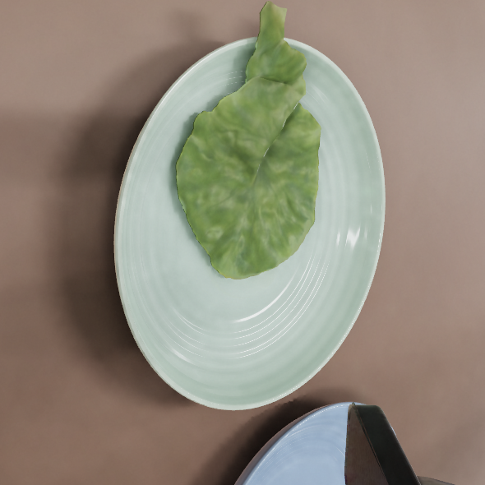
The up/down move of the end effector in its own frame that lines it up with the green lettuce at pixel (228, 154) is fifty millimetres up.
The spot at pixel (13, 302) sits one hundred forty-four millimetres from the gripper's fingertips.
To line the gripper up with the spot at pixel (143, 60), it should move twenty-two millimetres to the left and ninety-eight millimetres up.
